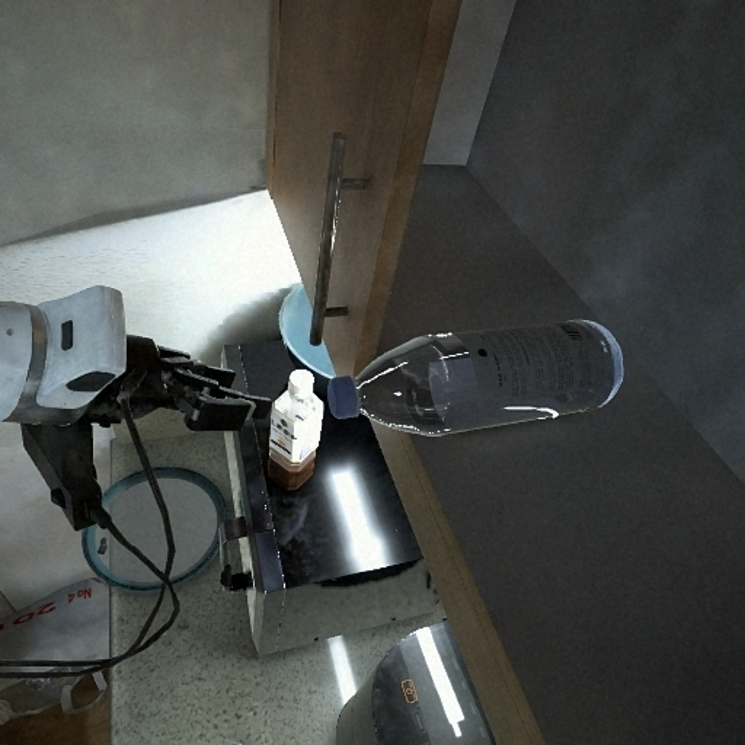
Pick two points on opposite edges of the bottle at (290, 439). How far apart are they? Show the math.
Actual size ≈ 6.9 cm
Edges: (269, 438), (318, 442)
Size in the image = √((318 − 269)² + (442 − 438)²) = 49 px
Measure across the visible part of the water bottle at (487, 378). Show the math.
Actual size ≈ 7.8 cm
Edges: (480, 330), (494, 426)
Size in the image = √((494 − 480)² + (426 − 330)²) = 97 px
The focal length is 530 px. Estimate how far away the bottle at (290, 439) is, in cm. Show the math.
Depth = focal length × actual size / size in the image = 530 × 6.9 / 49 = 74.6 cm
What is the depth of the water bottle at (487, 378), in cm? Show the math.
Depth = focal length × actual size / size in the image = 530 × 7.8 / 97 = 42.6 cm
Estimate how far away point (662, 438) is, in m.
0.495
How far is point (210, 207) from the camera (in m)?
0.827
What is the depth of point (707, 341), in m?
0.491
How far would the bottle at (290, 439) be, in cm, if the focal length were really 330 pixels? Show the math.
Depth = focal length × actual size / size in the image = 330 × 6.9 / 49 = 46.5 cm
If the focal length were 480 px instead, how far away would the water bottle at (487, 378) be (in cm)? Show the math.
Depth = focal length × actual size / size in the image = 480 × 7.8 / 97 = 38.6 cm
